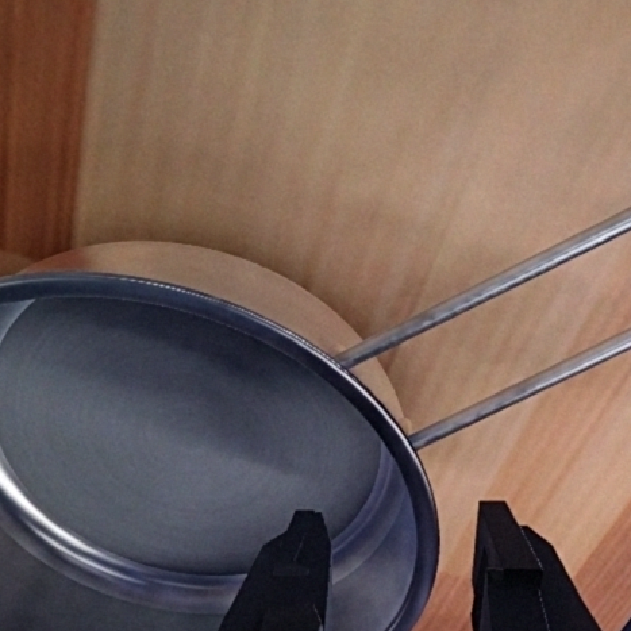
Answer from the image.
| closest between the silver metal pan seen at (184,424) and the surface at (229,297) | The surface at (229,297). |
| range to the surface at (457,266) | 117 mm. |
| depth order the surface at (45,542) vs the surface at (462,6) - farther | The surface at (45,542). |
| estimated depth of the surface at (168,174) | 115 mm. |
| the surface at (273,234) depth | 118 mm. |
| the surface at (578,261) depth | 114 mm. |
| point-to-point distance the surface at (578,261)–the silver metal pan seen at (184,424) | 82 mm. |
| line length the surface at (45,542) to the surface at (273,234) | 89 mm. |
